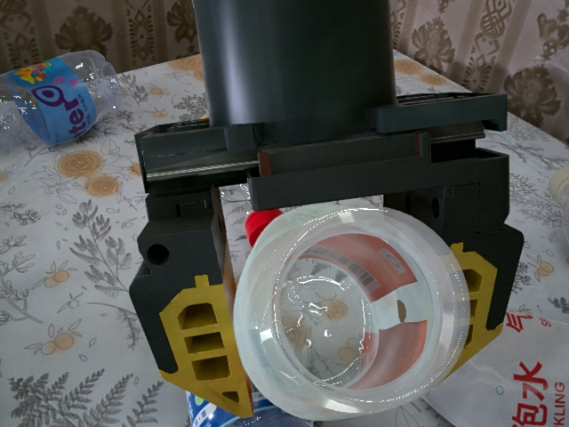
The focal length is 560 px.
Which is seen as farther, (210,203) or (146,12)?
(146,12)

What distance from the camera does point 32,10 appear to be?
605 mm

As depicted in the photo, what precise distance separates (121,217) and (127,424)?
7.13 inches

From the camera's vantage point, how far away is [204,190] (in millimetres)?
169

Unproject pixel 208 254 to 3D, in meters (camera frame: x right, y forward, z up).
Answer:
(-0.021, 0.151, -0.011)

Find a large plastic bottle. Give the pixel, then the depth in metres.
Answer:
(61, 81), 0.516 metres

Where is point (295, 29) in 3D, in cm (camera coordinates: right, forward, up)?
(0.3, 14.1, 4.6)

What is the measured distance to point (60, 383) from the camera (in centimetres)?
33.6

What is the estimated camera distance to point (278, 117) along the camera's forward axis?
0.480 feet

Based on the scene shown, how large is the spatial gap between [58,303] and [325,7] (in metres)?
0.314

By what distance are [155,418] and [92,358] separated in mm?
60

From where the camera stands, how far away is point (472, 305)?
17.2 cm

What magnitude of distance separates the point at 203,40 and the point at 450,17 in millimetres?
568

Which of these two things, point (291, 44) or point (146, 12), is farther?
point (146, 12)

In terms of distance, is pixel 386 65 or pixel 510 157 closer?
pixel 386 65

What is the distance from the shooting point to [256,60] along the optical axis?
0.474 feet

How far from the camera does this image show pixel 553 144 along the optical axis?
0.573m

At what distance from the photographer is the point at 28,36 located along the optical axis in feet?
2.027
